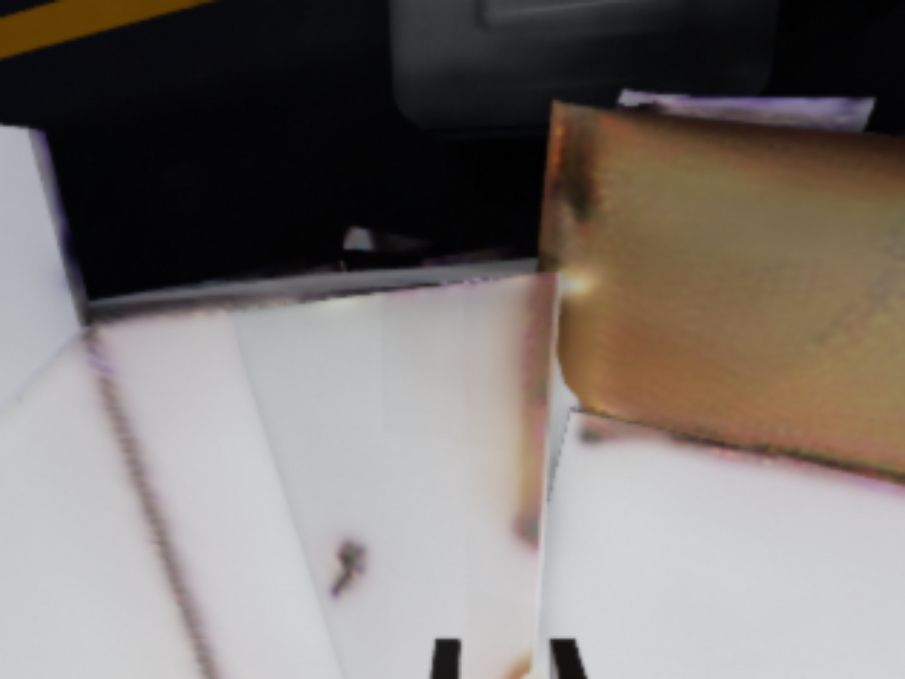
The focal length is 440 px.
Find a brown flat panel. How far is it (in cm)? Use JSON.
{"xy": [852, 244], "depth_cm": 17.3}
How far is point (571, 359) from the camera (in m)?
0.229
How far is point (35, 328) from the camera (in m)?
0.275
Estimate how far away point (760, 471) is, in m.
0.215
